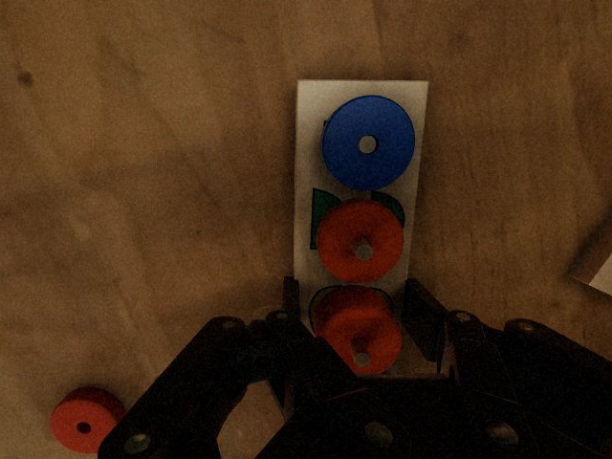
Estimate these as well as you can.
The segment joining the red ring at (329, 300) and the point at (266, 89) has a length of 9.7cm.
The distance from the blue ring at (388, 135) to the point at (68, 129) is 13.8cm.
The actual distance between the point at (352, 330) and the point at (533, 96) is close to 13.0cm.
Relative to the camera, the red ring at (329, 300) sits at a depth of 15.1cm.
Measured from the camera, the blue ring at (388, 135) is 13.2cm away.
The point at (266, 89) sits 14.6cm from the camera.
